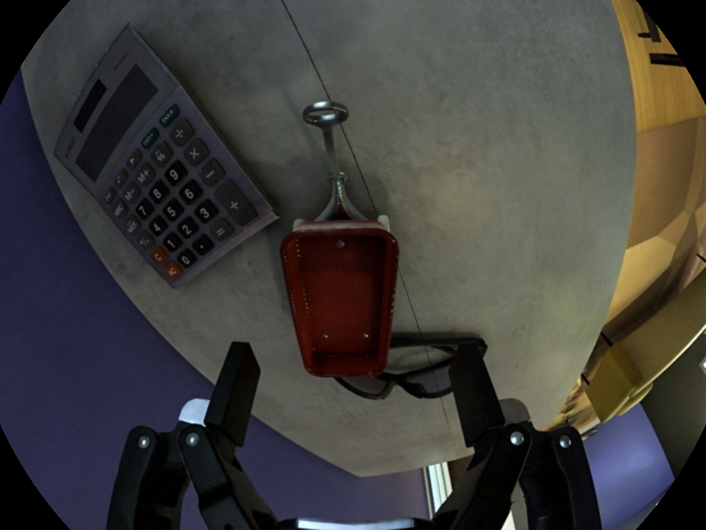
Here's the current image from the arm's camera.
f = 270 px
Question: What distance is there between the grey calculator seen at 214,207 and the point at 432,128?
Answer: 12.0cm

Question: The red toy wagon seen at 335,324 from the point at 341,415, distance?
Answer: 18.3cm

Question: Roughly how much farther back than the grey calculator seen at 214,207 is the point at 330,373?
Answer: 3.1cm

